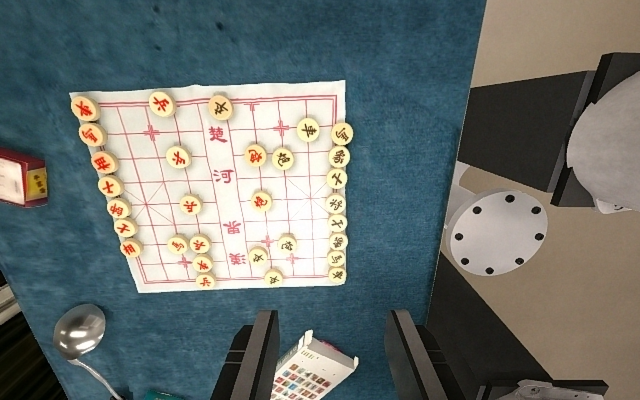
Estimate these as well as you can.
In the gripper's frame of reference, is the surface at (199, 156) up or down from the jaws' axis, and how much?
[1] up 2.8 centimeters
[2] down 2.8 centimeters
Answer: 1
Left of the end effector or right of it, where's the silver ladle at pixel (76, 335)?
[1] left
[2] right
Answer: 1
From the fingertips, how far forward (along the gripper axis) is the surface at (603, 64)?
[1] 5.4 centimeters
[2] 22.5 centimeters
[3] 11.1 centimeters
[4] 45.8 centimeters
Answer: 2
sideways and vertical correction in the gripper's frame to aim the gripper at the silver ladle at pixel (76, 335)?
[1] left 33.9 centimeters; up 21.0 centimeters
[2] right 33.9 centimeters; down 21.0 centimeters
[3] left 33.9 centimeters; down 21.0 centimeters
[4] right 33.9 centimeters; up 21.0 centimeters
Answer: 3
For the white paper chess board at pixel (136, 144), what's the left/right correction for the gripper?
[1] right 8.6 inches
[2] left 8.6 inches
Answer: 2
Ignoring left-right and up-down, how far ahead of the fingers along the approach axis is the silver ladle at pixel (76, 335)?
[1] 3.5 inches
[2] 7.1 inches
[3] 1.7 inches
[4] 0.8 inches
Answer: 2
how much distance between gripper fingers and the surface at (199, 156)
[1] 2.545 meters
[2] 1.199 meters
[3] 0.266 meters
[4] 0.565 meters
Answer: 3
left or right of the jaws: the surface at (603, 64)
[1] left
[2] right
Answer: 2
